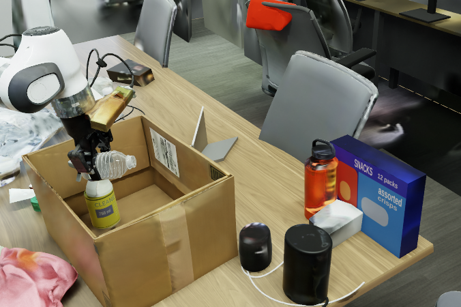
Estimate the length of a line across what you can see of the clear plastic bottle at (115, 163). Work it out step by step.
Physical size ≈ 6.3 cm
Endpoints: (113, 150), (118, 177)
Size in the image = √((118 − 113)² + (177 − 150)²) = 27 px
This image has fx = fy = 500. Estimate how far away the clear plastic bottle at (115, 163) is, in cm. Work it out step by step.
Distance from the camera = focal length × physical size ÷ size in the image = 500 × 6.3 ÷ 27 = 116.7 cm
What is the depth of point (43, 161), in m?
1.365
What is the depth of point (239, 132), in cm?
195.7
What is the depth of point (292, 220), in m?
1.474
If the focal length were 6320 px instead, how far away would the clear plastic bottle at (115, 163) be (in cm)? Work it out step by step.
Distance from the camera = focal length × physical size ÷ size in the image = 6320 × 6.3 ÷ 27 = 1474.7 cm
